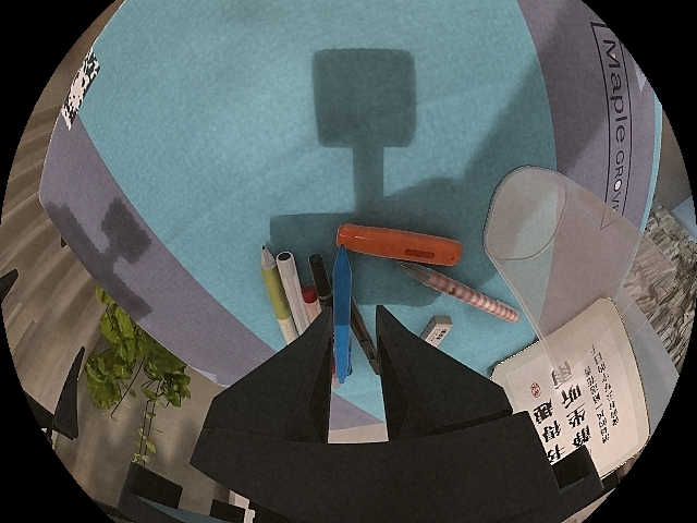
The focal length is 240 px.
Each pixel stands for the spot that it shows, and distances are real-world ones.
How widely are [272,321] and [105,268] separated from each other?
182 millimetres

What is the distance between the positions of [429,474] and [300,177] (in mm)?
121

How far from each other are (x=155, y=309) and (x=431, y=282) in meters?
0.25

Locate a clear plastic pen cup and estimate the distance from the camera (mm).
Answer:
(586, 302), 54 mm

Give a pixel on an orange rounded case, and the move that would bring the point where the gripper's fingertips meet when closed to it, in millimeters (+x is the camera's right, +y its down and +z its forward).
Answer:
(384, 242), offset (16, -36, 7)

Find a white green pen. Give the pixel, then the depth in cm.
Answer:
(268, 264), 13.3 cm

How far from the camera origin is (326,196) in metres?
0.12

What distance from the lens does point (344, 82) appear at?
0.279 ft

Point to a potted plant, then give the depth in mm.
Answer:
(101, 367), 297 mm

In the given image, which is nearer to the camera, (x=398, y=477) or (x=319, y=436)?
(x=398, y=477)

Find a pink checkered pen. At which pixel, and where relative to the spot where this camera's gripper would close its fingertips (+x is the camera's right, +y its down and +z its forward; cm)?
[477,300], offset (9.0, 0.1, 3.9)

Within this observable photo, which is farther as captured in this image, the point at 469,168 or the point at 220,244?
the point at 220,244

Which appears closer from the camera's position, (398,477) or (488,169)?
(398,477)

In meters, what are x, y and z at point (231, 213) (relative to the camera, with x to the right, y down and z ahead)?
(-0.066, -0.027, 0.123)

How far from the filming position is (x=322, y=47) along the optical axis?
74 mm

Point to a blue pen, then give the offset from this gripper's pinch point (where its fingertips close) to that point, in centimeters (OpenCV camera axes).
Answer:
(342,351), offset (-0.7, 4.0, 5.4)

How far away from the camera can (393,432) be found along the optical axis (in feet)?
0.25

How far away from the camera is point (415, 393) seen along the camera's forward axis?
0.05m

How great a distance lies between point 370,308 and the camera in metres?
0.17

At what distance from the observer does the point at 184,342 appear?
21.2cm

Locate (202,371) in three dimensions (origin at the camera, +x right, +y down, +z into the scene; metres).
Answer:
(-0.193, 0.144, 0.255)

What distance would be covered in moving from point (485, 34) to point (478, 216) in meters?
0.10

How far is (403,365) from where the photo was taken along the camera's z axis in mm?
60
